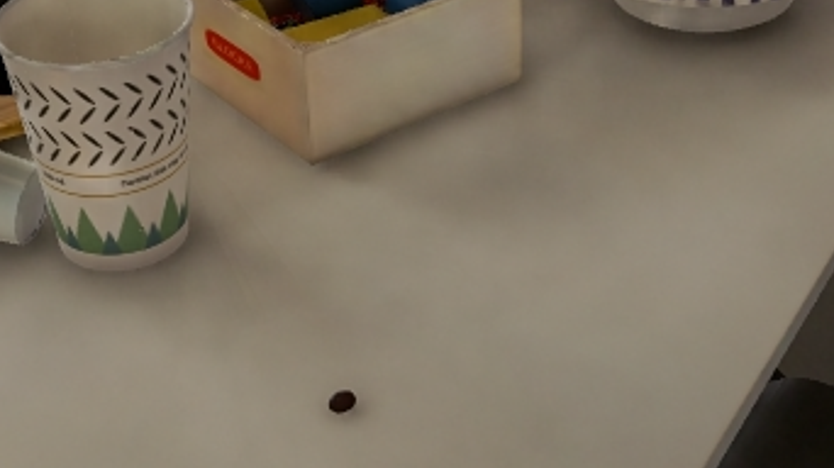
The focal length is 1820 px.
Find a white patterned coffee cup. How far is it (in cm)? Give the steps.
Pixel: (118, 40)
Edge pixels: (21, 120), (190, 120)
Size in pixels = 190 - 21 = 169 px
Actual size ~ 7.3 cm
Distance from the camera = focal length * actual size / size in pixels = 1820 * 7.3 / 169 = 78.6 cm
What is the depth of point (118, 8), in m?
0.828
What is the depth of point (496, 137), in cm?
89.4
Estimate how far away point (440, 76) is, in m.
0.907
